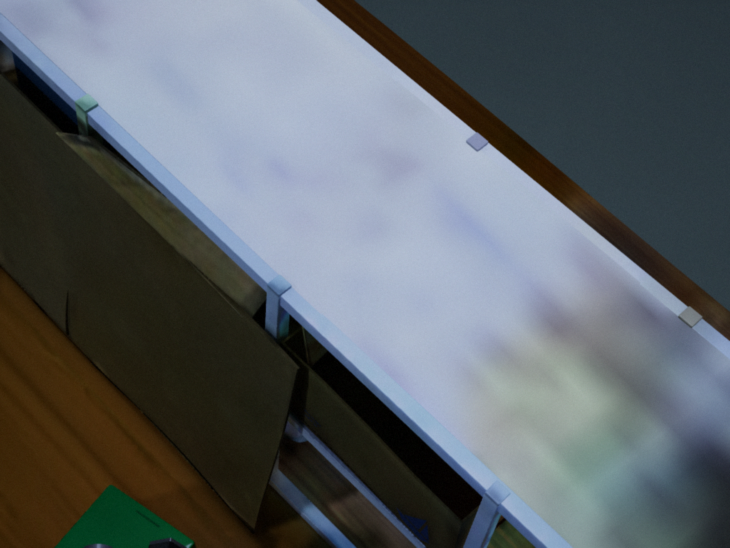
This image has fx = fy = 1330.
(1) From where this photo was taken, how far away is the cardboard sheet seen at 232,372?
Solution: 7.2 ft
(2) What's the distance from my viewpoint to the surface at 50,285?
Solution: 8.4 ft
(3) Am I right that the surface at 75,373 is closer to the camera than the surface at 184,261, or not?
Solution: no
(4) the surface at 40,371 or the surface at 279,369 nearer to camera
Solution: the surface at 279,369
(5) What depth does the camera see the surface at 103,240 at?
Solution: 7.5 ft
